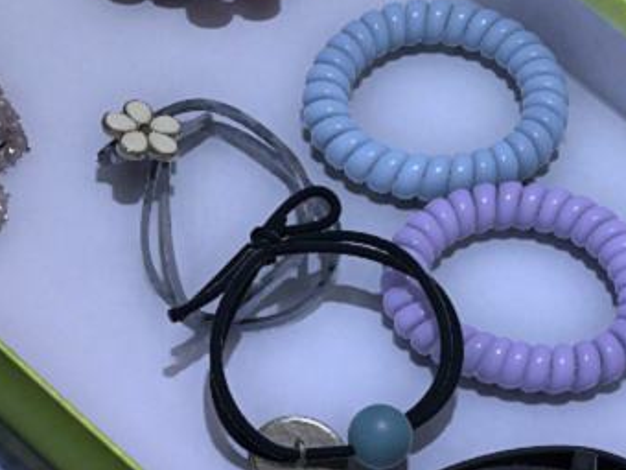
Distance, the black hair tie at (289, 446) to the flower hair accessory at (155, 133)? 79 mm
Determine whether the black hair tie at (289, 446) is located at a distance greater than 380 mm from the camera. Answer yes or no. yes
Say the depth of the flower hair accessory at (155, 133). 812 mm
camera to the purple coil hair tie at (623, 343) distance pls 787 mm
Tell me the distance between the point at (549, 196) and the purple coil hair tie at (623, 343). 39 mm
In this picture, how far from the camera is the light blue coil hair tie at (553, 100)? 830 mm
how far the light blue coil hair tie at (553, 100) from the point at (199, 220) 77 mm
